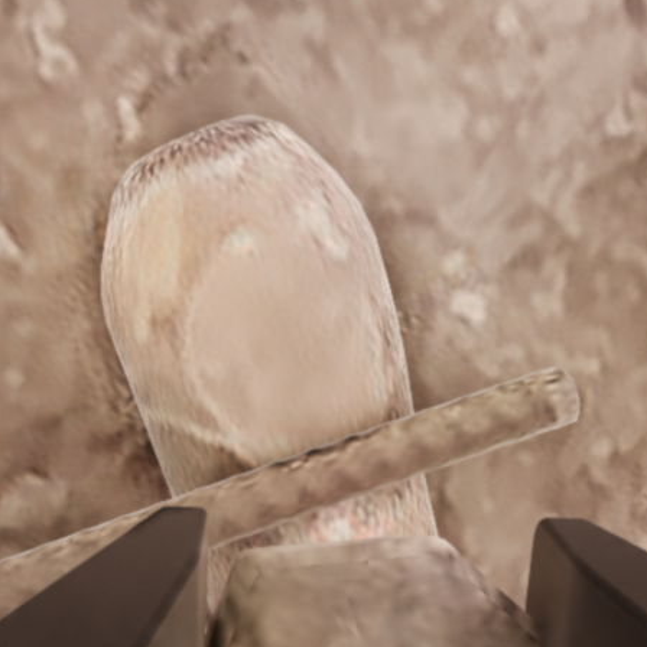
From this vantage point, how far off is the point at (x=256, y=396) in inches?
8.1
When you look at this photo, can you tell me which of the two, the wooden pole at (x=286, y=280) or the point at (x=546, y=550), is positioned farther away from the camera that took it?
wooden pole at (x=286, y=280)
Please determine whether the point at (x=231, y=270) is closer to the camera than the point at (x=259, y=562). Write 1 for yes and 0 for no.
0
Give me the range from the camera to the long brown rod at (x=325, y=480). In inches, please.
7.9
